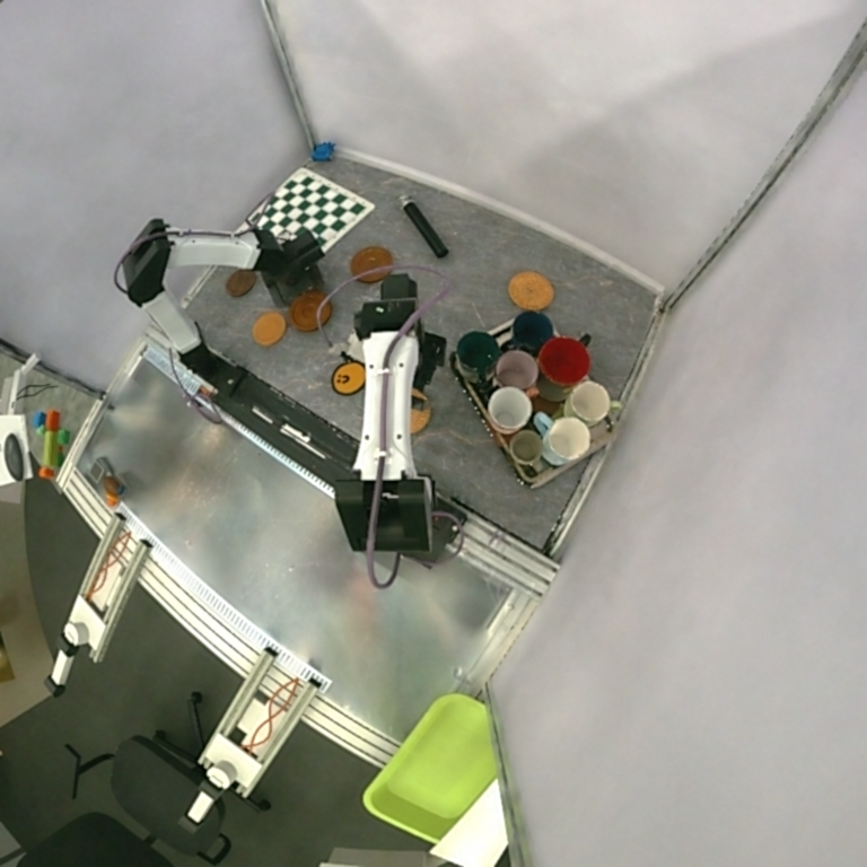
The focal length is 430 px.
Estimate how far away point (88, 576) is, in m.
0.843
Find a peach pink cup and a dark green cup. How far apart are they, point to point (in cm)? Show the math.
Peach pink cup: at (504, 412), depth ≈ 91.4 cm
Dark green cup: at (474, 356), depth ≈ 94.5 cm
Difference across the image ≈ 13.9 cm
Depth difference = 94.5 − 91.4 = 3.1 cm
Straight-line distance = √(difference across the image² + depth difference²) = √(13.9² + 3.1²) = 14.2 cm
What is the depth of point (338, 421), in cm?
93.6
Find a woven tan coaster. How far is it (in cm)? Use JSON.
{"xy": [532, 283], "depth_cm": 98.4}
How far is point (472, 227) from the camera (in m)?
1.039
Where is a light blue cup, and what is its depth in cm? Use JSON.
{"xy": [563, 443], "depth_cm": 89.0}
